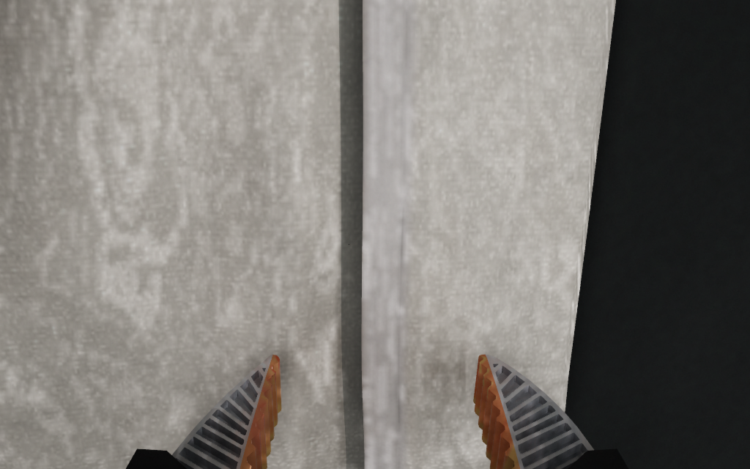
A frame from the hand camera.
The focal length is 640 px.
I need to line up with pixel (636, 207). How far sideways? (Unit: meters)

Something like 0.074 m right.

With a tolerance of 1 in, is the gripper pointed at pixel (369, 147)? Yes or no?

no

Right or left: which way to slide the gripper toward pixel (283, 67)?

That's left.

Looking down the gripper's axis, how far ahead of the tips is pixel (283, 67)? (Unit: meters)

Estimated 0.017 m.

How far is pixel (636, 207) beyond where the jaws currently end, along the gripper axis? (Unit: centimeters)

Something like 3.8 cm.

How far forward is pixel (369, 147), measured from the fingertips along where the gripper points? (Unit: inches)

About 0.5 in.

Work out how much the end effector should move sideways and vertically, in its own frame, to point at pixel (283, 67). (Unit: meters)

Shift 0.021 m left and 0.077 m up.

